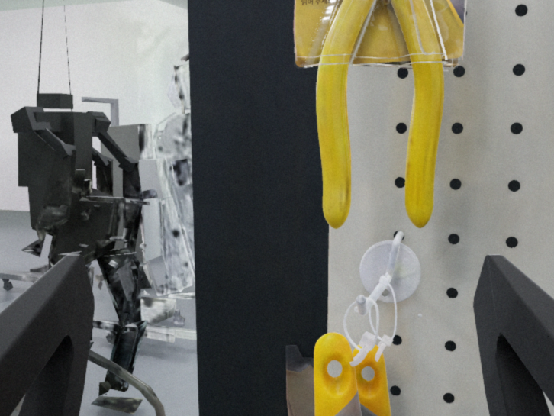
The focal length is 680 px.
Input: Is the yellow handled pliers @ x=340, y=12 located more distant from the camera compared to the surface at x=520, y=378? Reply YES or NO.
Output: YES
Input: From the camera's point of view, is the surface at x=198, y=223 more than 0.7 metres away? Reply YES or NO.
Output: NO
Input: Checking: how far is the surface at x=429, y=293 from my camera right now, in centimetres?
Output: 36.6 centimetres.
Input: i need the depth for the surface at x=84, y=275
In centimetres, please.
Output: Close to 12.7 centimetres.
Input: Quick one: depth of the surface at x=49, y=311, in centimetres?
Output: Close to 10.8 centimetres.
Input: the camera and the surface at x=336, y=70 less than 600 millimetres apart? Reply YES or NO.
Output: YES
